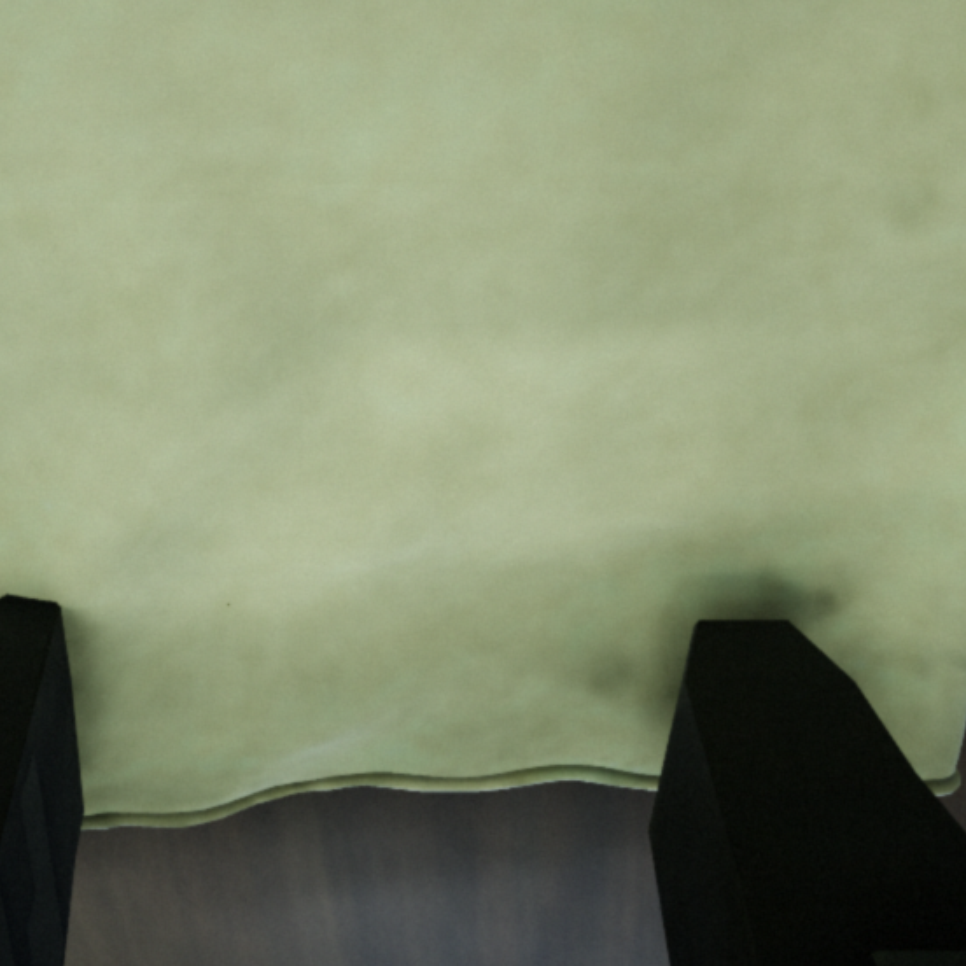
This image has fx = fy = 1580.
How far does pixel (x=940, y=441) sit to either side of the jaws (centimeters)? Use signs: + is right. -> +4.5
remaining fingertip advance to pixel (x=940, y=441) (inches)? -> 0.2
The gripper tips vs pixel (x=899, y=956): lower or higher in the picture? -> higher
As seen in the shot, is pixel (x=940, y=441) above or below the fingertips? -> above
